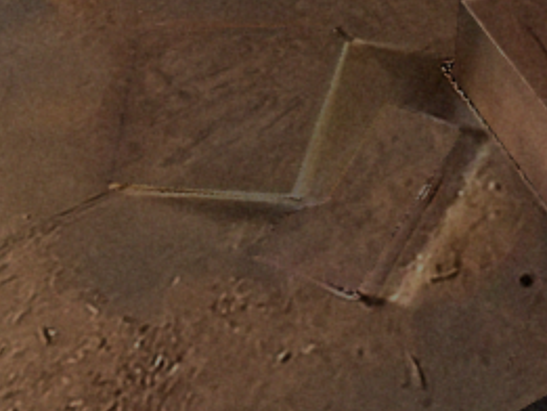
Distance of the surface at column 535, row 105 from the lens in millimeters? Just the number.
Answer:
477
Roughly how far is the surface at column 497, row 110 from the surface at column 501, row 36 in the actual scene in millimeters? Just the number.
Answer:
39
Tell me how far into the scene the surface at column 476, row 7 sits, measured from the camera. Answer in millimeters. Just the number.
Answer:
509
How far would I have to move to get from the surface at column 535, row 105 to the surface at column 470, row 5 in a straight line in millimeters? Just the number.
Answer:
65
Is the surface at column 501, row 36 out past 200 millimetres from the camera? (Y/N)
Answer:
Y
